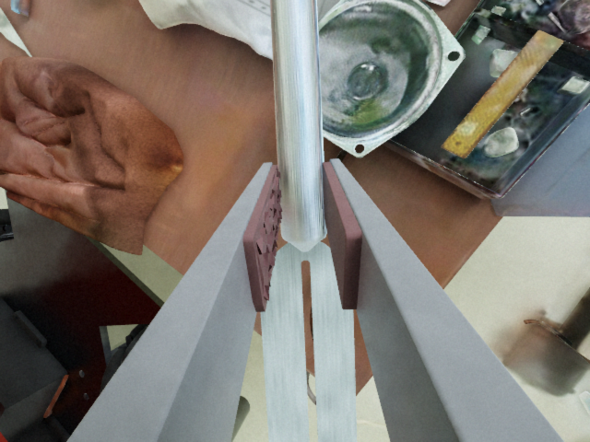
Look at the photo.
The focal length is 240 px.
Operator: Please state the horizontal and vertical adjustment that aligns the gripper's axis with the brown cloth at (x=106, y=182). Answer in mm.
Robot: Aligning the claw with the brown cloth at (x=106, y=182) in the tool frame takes 168mm to the left and 35mm down.
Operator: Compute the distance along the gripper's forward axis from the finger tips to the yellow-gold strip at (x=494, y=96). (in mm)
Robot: Something like 67mm.
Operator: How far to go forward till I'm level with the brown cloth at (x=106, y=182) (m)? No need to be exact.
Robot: 0.11m in the pointing direction.
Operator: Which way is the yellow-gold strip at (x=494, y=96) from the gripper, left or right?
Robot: Right, as far as I can tell.
